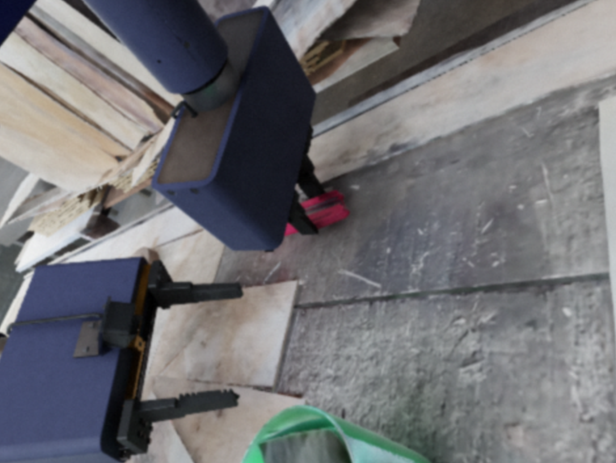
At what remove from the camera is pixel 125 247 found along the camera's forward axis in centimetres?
86.0

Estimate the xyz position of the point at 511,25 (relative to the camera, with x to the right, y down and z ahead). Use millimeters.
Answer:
(316, -318, 678)

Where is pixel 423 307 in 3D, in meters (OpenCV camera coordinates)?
(0.075, 0.049, 0.288)

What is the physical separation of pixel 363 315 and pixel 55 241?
106.0 centimetres

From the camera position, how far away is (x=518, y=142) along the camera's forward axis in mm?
287

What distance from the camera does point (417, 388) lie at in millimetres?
266

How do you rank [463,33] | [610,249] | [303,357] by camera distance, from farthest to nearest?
1. [463,33]
2. [303,357]
3. [610,249]

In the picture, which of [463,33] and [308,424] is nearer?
[308,424]

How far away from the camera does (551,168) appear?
0.853 ft

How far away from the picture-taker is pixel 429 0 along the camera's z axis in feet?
6.065

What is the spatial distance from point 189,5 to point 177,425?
14.58 inches

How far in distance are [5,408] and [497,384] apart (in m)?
0.306

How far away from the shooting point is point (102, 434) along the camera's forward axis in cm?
29.5

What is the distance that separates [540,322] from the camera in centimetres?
22.7

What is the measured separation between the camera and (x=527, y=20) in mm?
657

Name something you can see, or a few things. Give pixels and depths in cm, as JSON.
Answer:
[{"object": "red utility knife", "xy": [329, 211], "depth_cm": 39.5}]

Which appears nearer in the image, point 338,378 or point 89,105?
point 338,378

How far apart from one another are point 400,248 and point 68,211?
0.948 metres
